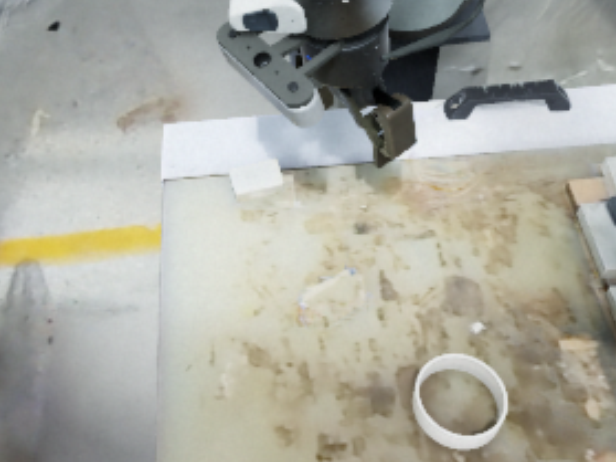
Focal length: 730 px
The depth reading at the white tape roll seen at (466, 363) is 2.5 feet.
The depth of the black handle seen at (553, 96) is 3.1 feet.
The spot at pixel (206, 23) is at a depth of 7.8 feet.
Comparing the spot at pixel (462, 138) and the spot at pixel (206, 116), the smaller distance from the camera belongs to the spot at pixel (462, 138).
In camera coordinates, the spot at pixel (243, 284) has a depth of 2.7 feet.
